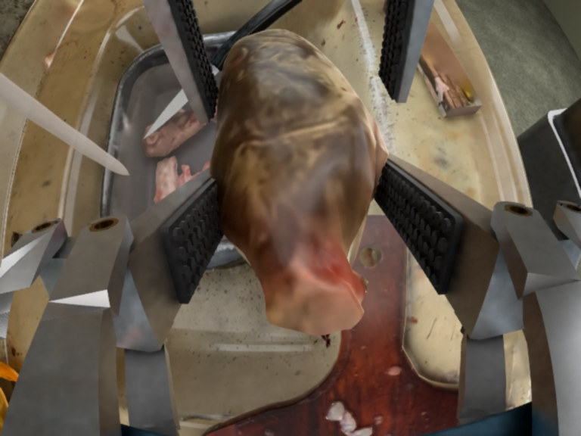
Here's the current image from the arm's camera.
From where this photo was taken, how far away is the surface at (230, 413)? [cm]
20.7

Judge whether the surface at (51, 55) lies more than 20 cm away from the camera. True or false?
True.

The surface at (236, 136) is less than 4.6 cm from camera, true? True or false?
False.

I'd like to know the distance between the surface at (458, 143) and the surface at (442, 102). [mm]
40

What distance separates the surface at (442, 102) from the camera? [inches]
9.2

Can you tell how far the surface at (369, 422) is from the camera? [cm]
17.4

